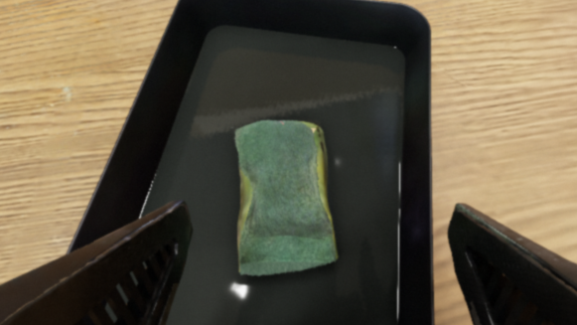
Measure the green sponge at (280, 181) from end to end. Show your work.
Physical size ≈ 9.0 cm
Opposite edges: (274, 120), (289, 272)
Size in pixels = √((289 - 274)² + (272 - 120)²) = 153 px
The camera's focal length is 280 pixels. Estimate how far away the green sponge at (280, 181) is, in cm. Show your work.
Depth = focal length × physical size / size in pixels = 280 × 9.0 / 153 = 16.5 cm
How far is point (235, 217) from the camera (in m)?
0.18
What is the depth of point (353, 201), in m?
0.19
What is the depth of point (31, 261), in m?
0.18
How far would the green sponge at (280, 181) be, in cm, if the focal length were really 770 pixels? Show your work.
Depth = focal length × physical size / size in pixels = 770 × 9.0 / 153 = 45.3 cm
